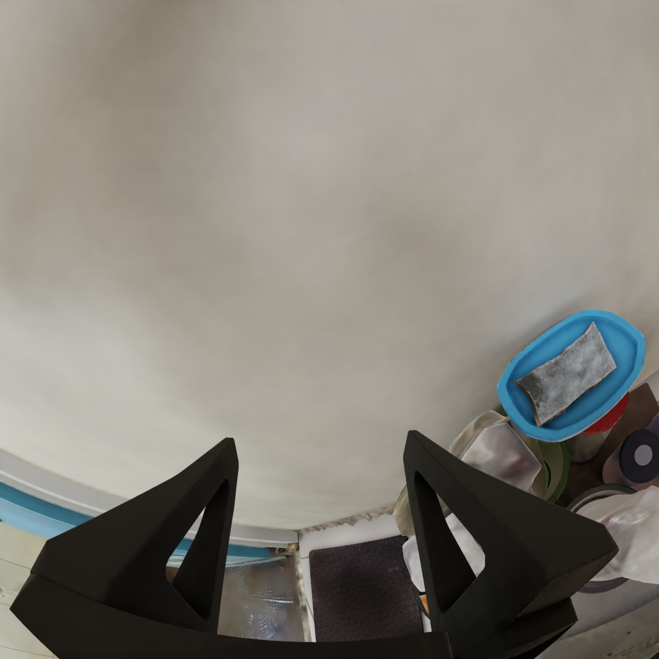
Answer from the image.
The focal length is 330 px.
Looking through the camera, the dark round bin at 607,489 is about 0.300 m away.
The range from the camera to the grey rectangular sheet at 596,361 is 0.233 m.
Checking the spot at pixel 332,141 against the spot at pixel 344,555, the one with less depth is the spot at pixel 332,141.
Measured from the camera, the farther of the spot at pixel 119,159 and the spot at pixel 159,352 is the spot at pixel 159,352.
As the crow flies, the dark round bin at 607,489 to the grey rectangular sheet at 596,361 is 0.246 m.
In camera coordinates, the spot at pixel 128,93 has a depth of 0.113 m.
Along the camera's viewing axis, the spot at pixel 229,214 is 0.177 m out.
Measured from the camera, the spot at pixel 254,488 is 0.548 m away.
